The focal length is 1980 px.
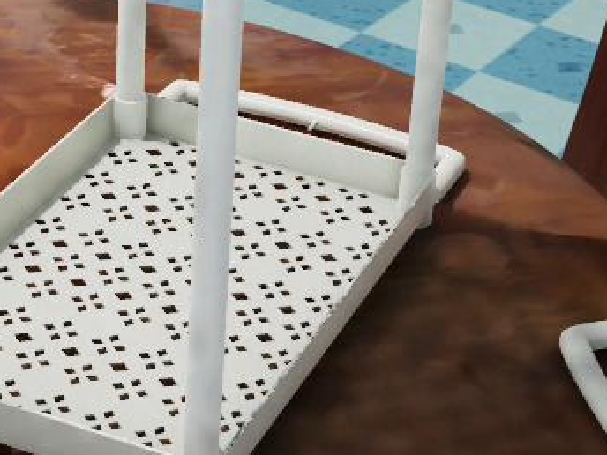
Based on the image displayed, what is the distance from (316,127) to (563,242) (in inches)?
6.89

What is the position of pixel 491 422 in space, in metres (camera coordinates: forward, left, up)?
(0.954, -0.090, -0.094)

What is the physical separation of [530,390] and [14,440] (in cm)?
25.6

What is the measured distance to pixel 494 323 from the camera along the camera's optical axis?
3.369 feet

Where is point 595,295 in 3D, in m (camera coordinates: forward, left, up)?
(1.056, -0.156, -0.036)

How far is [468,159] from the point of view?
117.3 cm

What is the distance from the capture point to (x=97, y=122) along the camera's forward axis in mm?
1130

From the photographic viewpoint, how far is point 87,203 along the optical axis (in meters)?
1.089

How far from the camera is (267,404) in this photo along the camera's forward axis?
909 millimetres

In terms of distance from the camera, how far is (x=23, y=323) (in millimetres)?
985

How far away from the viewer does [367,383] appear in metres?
0.974

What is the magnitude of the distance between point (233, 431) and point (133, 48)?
0.287 meters

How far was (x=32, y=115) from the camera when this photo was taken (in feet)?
3.884

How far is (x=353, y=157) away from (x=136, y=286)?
0.533 feet

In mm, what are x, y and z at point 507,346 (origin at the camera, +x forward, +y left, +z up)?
(1010, -104, -61)

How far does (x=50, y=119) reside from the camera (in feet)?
3.876
